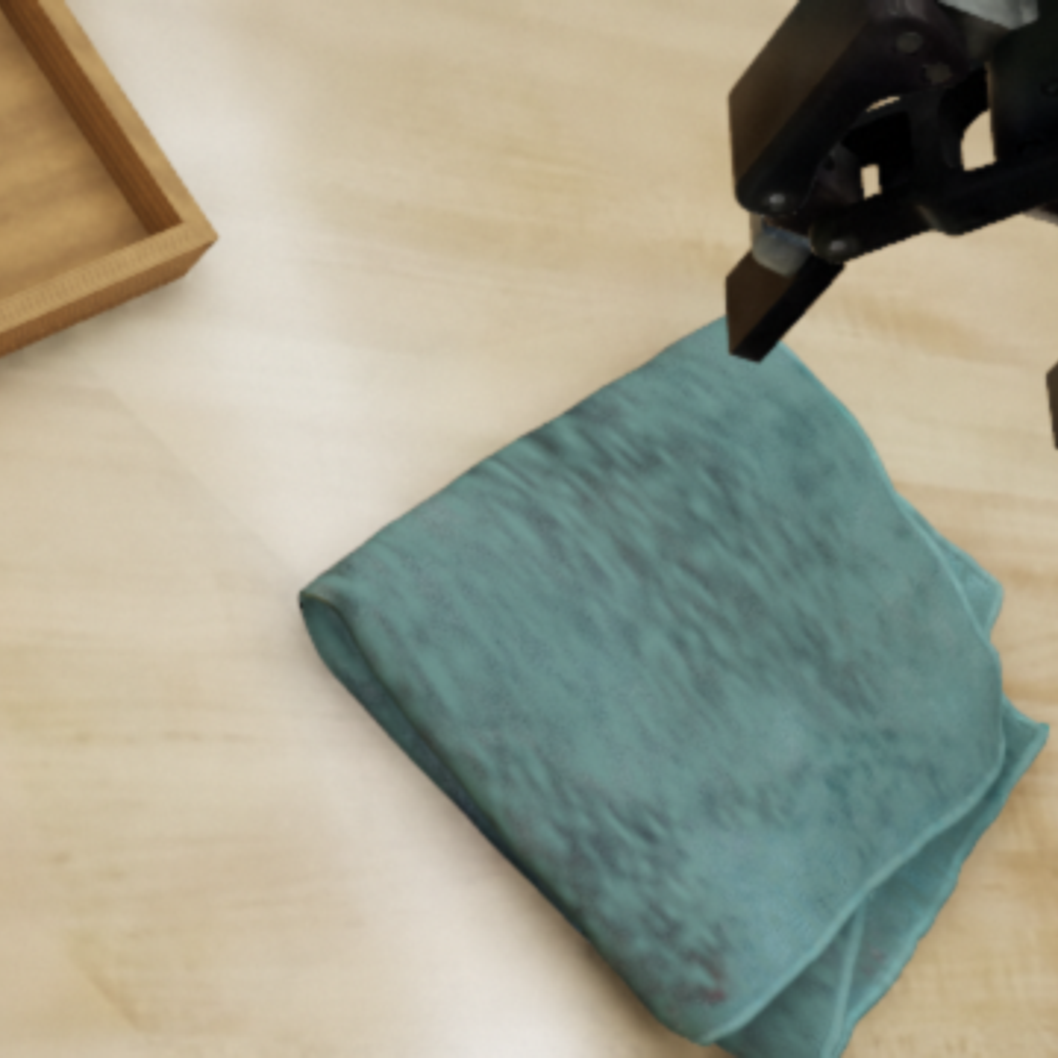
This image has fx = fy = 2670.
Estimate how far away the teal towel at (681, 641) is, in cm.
85.1
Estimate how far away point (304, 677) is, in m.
0.755
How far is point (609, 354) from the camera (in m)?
0.869
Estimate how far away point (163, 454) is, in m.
0.758
